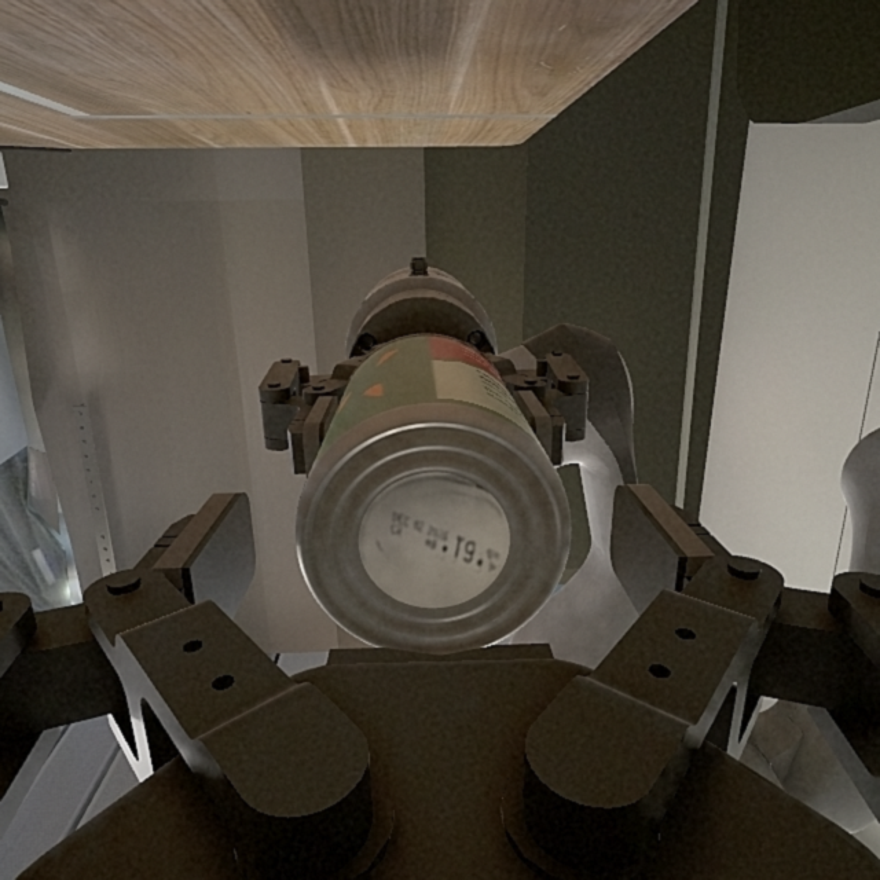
Is the closest approach of the TCP's axis to pixel (x=616, y=365) within 2 in? Answer: no
How far off is pixel (x=274, y=32) from the hand's fingertips? Answer: The distance from the fingertips to pixel (x=274, y=32) is 13.6 in.
How far does the arm still need to advance before the fingertips are even with pixel (x=567, y=30)? Answer: The gripper's remaining advance to be level with pixel (x=567, y=30) is 11.1 in.
Lateral shift needed to align the end effector with pixel (x=567, y=30)? Answer: The left/right gap between the gripper fingers and pixel (x=567, y=30) measures 3.3 in to the right.
the depth at pixel (x=616, y=365)? Answer: Judging by eye, pixel (x=616, y=365) is 16.9 in from the camera.
